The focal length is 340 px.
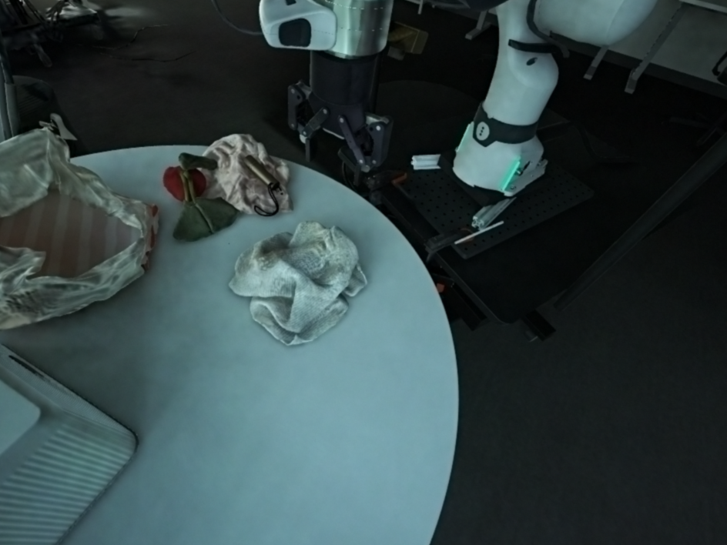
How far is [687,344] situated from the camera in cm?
157.2

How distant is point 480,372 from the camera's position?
1359 mm

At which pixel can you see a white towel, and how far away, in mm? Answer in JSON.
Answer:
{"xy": [266, 272], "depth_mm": 547}

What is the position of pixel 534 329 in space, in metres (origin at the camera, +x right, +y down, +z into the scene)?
(0.699, 0.235, 1.393)

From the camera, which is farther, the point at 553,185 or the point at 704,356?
the point at 704,356

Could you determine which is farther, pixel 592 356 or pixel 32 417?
pixel 592 356

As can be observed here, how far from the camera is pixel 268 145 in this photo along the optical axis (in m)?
2.136

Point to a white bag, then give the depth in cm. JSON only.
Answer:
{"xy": [37, 210], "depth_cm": 63.8}

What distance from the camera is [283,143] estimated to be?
217.0 centimetres

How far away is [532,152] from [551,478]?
42.62 inches

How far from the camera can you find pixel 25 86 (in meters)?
1.304

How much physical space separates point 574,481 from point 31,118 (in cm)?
230.6

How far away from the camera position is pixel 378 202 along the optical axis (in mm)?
804

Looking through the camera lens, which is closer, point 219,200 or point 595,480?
point 219,200

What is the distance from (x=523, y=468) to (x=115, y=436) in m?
1.237

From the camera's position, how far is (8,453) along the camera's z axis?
0.907 ft

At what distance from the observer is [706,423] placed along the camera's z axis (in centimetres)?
134.2

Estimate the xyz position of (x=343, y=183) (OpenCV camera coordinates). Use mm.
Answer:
(-117, -521, 1995)

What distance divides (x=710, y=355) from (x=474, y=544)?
1.420m
